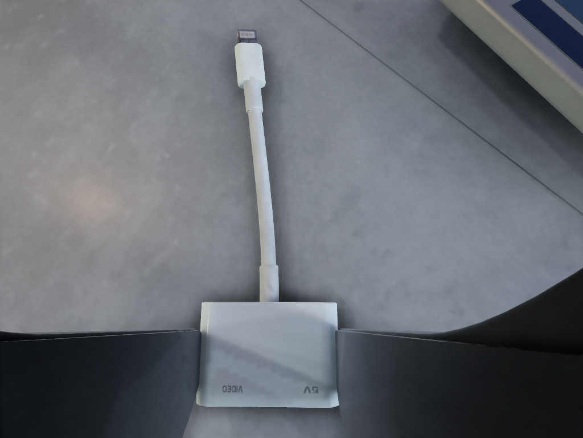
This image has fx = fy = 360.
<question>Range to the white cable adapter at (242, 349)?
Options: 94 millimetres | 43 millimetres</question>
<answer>94 millimetres</answer>
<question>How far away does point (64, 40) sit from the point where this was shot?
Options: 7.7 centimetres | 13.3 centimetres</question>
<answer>13.3 centimetres</answer>
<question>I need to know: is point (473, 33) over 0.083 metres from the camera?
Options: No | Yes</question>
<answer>Yes</answer>
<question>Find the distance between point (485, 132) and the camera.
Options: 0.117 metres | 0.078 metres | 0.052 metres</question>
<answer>0.117 metres</answer>
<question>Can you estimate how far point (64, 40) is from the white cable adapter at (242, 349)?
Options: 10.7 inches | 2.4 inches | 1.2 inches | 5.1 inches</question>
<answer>5.1 inches</answer>
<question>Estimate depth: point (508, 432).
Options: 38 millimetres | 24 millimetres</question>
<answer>24 millimetres</answer>
